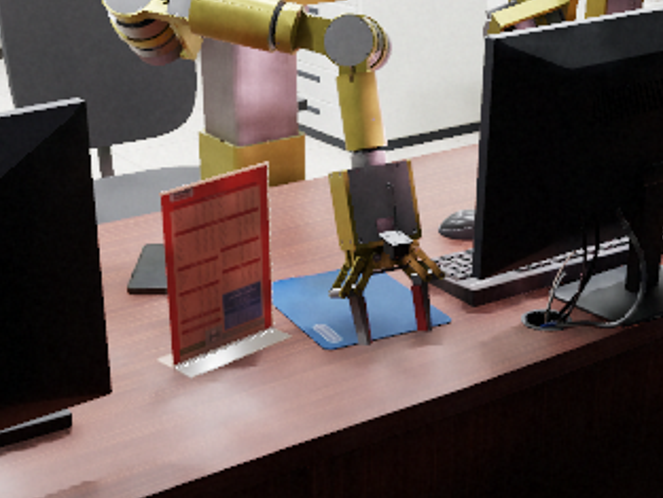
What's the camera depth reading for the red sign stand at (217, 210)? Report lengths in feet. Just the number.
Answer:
4.5
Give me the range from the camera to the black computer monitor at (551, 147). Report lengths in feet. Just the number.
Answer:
4.6
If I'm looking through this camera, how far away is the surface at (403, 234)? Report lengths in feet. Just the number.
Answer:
4.7
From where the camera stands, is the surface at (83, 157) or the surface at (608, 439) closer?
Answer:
surface at (83, 157)
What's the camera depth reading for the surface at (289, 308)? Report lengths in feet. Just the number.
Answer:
5.1
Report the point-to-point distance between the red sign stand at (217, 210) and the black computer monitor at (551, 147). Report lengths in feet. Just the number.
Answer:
1.3
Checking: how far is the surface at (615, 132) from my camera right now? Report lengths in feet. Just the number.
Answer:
4.8
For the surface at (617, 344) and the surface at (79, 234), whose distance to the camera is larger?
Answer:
surface at (617, 344)
